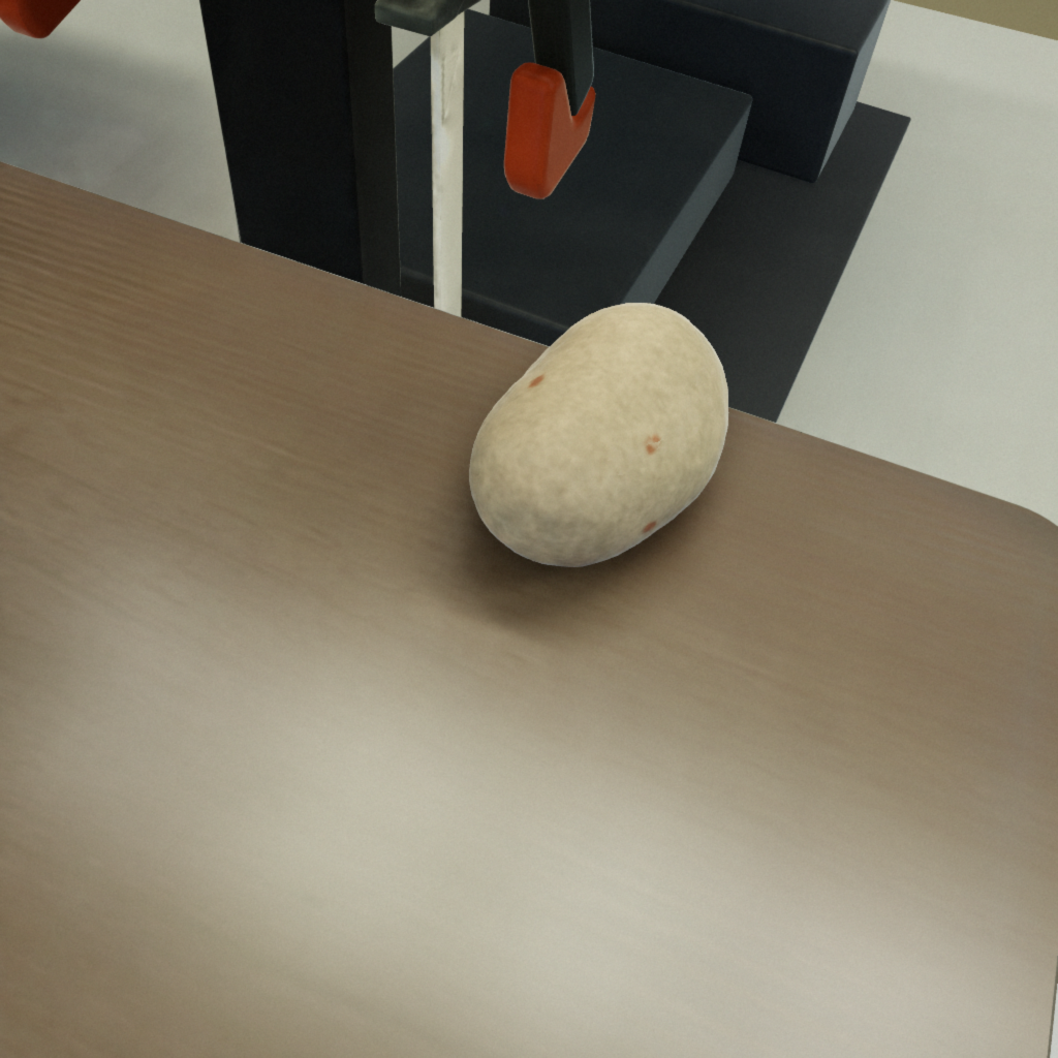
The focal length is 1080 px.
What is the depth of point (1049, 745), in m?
0.188
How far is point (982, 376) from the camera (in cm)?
131.1
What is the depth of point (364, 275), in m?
0.577
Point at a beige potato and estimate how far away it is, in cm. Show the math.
Location: (625, 368)
Endpoints: (502, 543), (706, 338)
Span in pixels = √((706 - 502)² + (543 - 338)²) = 289 px
Physical span ≈ 5.3 cm
Depth = focal length × physical span / span in pixels = 1080 × 5.3 / 289 = 19.8 cm
